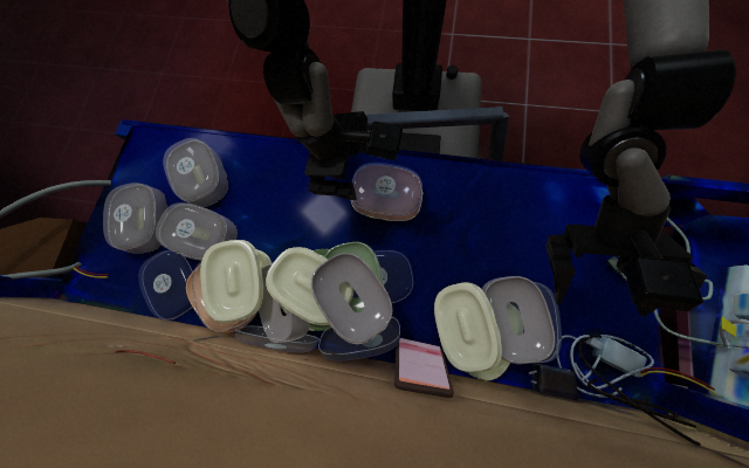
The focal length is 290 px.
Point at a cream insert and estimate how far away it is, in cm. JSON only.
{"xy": [231, 274], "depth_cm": 49.6}
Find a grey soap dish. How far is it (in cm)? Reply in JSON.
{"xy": [363, 330], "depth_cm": 43.0}
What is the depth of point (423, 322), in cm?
52.1
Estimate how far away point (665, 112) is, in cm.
25.7
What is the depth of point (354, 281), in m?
0.455
